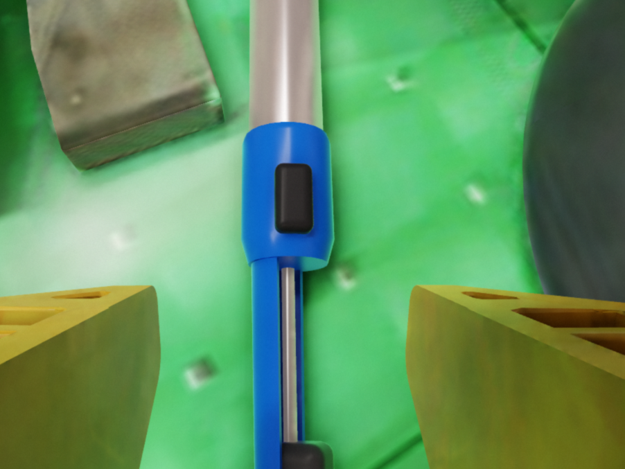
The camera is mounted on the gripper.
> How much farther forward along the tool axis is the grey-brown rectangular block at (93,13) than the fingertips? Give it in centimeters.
About 10.0 centimeters, forward only.
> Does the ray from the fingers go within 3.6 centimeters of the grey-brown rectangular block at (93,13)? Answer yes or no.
No
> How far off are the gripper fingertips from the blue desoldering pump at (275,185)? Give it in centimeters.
About 5.9 centimeters.
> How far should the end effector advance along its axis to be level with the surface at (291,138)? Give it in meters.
0.069 meters ahead.
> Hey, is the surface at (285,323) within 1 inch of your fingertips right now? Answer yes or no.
No
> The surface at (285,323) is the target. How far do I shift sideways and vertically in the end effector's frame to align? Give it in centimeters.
The gripper should go 0.2 centimeters to the right and 3.2 centimeters down.
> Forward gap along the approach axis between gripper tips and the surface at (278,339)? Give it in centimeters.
Looks like 4.2 centimeters.
